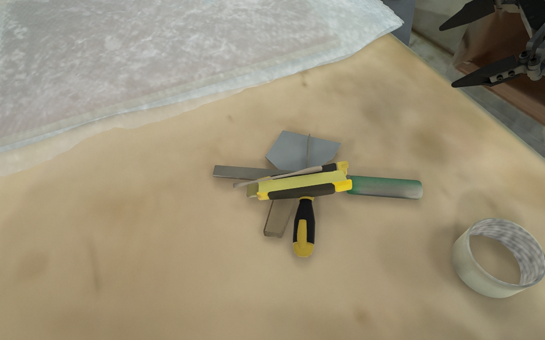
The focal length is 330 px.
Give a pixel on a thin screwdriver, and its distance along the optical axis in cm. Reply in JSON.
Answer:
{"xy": [305, 170], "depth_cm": 43.6}

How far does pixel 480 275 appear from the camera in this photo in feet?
1.187

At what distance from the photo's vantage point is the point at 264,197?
44.7cm

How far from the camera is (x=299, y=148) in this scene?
0.502 meters

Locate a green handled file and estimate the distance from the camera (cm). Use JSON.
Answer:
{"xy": [416, 193], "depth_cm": 44.1}

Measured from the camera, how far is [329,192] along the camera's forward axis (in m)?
0.431

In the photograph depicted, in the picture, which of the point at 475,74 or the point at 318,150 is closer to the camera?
the point at 475,74

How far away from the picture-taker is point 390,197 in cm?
45.5

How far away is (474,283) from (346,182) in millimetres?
184

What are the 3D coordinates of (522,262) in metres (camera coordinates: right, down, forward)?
(0.299, 0.111, 0.394)

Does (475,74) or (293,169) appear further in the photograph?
(293,169)

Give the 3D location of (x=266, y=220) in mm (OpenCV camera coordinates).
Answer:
(-8, 68, 438)

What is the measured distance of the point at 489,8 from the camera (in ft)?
1.282

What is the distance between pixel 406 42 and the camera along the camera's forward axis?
3.437 feet

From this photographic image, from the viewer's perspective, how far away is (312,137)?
51.2 cm

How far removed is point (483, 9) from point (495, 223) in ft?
0.843

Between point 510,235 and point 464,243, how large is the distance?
0.070m

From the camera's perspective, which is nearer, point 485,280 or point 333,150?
point 485,280

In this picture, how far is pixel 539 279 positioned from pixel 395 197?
0.568ft

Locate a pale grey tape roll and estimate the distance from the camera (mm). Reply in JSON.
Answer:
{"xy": [530, 253], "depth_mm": 381}
